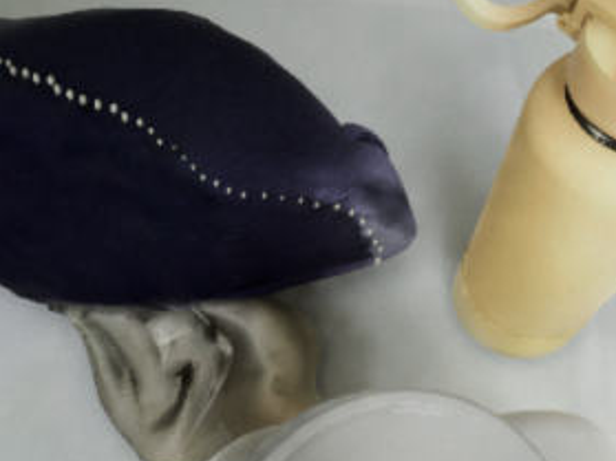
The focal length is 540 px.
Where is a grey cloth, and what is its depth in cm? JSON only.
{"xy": [252, 345], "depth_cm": 34.6}
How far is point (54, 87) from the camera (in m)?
0.313
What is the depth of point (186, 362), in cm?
35.3
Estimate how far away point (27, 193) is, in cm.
33.3
